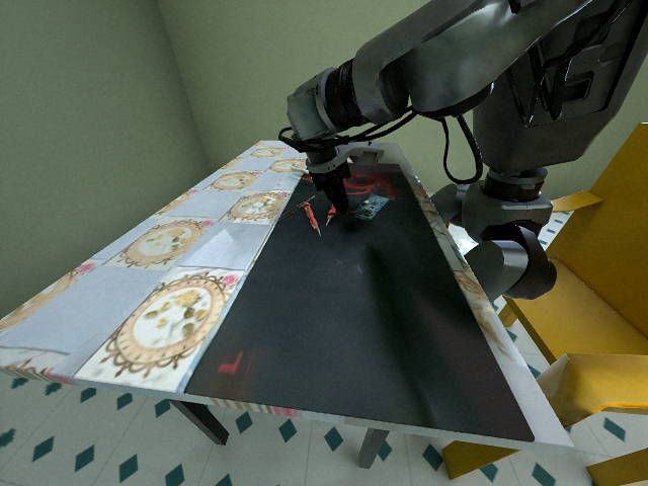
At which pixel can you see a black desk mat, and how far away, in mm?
[374, 318], 274 mm

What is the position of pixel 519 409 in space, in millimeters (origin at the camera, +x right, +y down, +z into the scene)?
(172, 146, 198)

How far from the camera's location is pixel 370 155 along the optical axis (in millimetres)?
350

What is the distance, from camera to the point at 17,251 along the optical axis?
44.24 inches

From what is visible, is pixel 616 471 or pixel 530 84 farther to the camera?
pixel 616 471

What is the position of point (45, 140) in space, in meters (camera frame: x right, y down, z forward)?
(-1.455, -0.536, 1.181)

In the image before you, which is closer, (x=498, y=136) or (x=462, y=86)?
(x=462, y=86)

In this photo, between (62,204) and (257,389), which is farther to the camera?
(62,204)

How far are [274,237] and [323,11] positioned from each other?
78.54 inches

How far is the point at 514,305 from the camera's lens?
639 mm

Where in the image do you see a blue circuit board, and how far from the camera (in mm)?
[377,201], 517 mm

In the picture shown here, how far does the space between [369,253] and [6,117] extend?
5.869ft

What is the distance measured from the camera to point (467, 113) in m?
1.788

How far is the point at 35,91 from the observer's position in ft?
3.717

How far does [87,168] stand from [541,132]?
2054 millimetres

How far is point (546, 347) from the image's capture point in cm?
53.7

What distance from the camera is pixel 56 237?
1262 mm

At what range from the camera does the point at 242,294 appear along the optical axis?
1.006 ft

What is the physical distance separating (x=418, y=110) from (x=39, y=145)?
1.861 m
